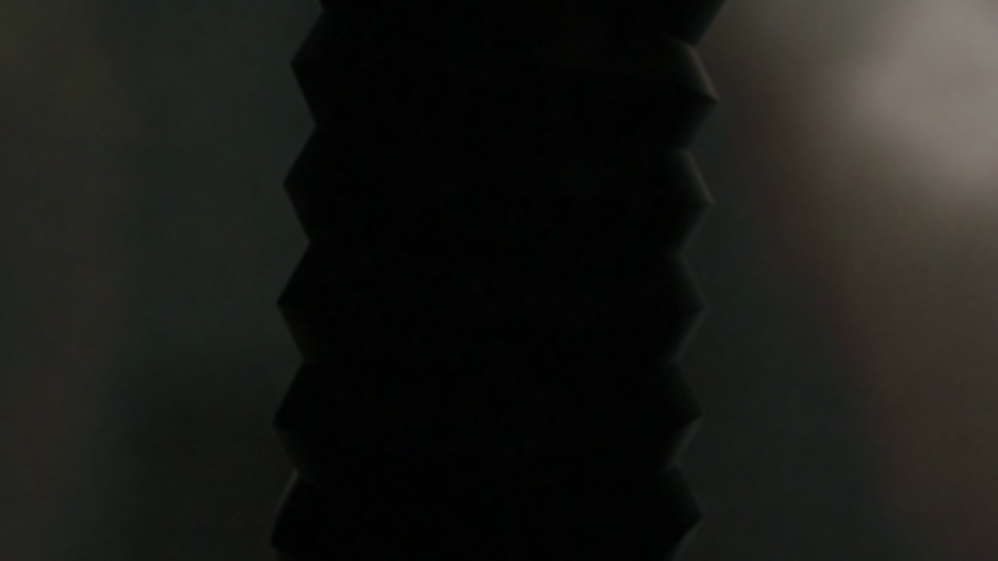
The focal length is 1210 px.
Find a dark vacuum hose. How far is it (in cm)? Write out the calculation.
Position in the image: (452, 157)
Edges: (289, 167), (699, 173)
Span in the image = sqrt((699 - 289)^2 + (173 - 167)^2) = 410 px
True span ≈ 3.2 cm
Distance = focal length * true span / span in the image = 1210 * 3.2 / 410 = 9.4 cm
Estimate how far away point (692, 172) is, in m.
0.101
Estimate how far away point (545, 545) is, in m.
0.088
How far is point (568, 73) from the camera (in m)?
0.088
